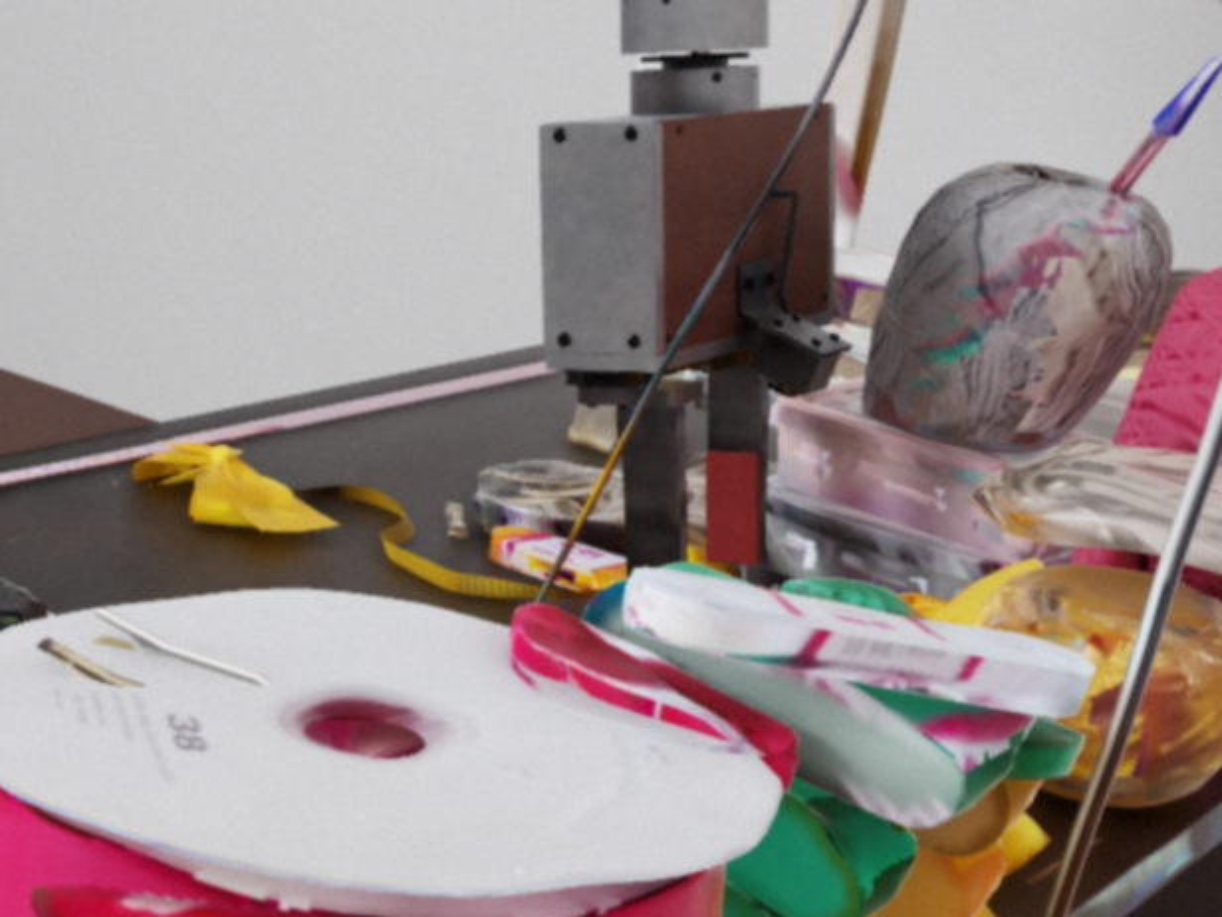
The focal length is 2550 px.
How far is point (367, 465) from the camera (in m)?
1.10
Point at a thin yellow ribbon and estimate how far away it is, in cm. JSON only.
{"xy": [393, 538], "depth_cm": 100.6}
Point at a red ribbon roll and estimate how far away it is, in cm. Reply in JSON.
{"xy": [227, 830], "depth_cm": 50.0}
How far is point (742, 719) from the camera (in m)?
0.60
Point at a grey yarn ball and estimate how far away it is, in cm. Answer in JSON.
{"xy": [1048, 306], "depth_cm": 93.0}
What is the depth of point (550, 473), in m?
1.09
